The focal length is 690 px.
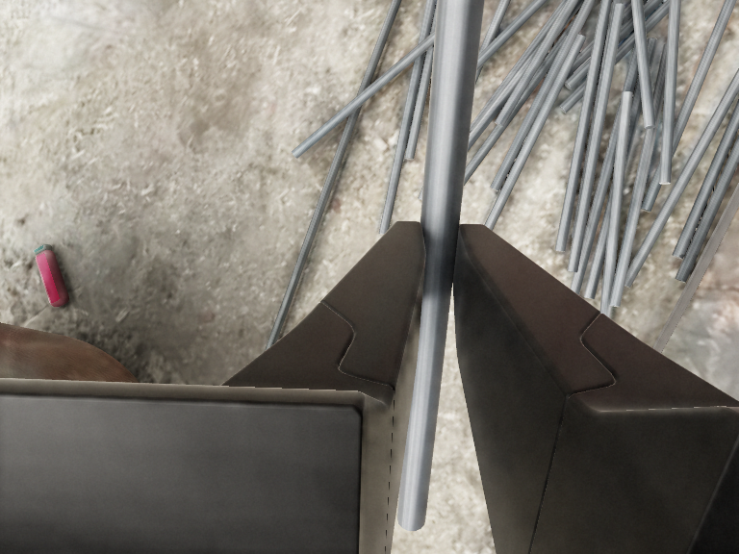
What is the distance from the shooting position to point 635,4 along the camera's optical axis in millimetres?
386

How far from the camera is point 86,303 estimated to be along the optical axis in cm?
50.9

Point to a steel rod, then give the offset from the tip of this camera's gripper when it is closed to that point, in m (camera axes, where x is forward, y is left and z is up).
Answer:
(712, 180), offset (0.262, -0.177, 0.049)

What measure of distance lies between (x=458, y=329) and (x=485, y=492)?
24mm

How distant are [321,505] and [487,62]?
0.418m

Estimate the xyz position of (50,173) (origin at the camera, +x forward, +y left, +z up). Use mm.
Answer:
(527, 245, 79)

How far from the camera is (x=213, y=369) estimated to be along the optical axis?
1.544ft

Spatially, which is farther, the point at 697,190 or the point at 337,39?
the point at 337,39

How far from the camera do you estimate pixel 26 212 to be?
0.531m

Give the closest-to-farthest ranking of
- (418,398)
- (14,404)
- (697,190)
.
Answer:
(14,404)
(418,398)
(697,190)

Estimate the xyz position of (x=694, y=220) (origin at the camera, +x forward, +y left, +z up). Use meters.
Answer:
(0.376, -0.178, 0.031)

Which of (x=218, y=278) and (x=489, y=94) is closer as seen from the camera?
(x=489, y=94)

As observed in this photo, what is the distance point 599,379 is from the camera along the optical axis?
0.064m

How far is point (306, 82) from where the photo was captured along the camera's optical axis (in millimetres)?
466

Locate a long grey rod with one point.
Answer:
(332, 175)

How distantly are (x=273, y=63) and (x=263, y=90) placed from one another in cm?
2.0

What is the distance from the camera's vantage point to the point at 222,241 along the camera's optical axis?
1.572 ft

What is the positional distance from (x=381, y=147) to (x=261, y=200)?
9.2 cm

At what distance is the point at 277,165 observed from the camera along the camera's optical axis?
0.467 m
